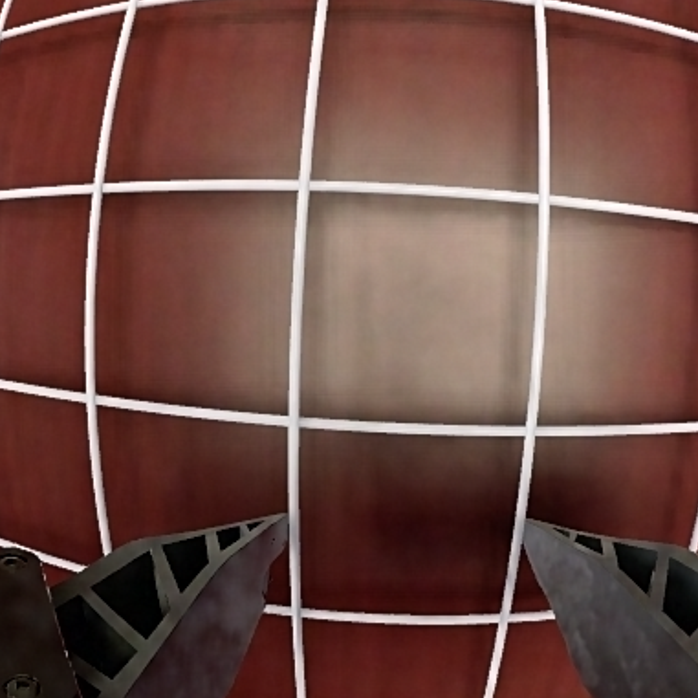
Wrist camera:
less depth (the surface at (178, 482) vs the white wire grid panel located at (314, 74)):
the white wire grid panel located at (314, 74)
the surface at (550, 33) depth:
10.2 centimetres
the surface at (621, 328) camera distance:
10.9 centimetres
estimated depth of the surface at (539, 308):
9.5 centimetres
lens-to-surface at (491, 222) distance:
10.9 centimetres
sensor-to-surface at (143, 68) distance:
11.3 centimetres
